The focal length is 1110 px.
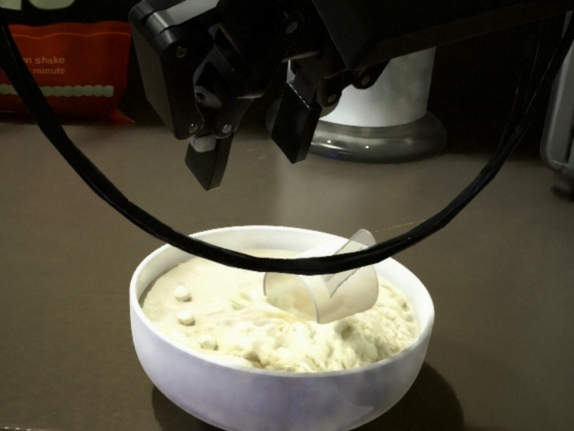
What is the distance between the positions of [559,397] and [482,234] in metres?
0.221

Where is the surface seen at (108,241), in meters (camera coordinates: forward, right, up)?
(0.792, -0.127, -0.018)

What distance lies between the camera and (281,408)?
53.7 cm

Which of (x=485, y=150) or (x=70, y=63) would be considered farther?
(x=485, y=150)

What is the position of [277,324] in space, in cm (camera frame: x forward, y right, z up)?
(57.7, -0.5, -5.7)

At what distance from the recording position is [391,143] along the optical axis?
98.3cm

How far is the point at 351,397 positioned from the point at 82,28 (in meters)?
0.518

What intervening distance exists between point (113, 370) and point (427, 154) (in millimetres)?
442

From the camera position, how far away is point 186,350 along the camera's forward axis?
0.539 meters

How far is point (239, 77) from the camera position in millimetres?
456

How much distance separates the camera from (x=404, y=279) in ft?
2.093

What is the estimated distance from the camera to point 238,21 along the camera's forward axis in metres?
0.429

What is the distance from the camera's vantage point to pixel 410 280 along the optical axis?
633 mm

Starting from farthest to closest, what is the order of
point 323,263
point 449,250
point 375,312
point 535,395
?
point 449,250
point 535,395
point 375,312
point 323,263

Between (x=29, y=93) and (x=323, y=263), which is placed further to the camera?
(x=323, y=263)

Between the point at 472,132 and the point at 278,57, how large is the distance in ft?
2.130

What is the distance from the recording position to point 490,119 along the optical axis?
3.646 feet
